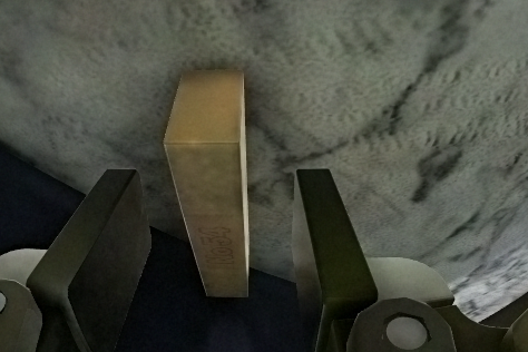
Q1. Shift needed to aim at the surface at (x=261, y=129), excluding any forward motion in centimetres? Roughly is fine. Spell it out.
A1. One centimetre right and one centimetre up.

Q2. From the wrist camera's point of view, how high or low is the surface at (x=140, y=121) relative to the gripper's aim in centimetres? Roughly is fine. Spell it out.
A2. One centimetre up.

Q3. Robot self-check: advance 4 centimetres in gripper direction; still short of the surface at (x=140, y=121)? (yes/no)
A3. No.

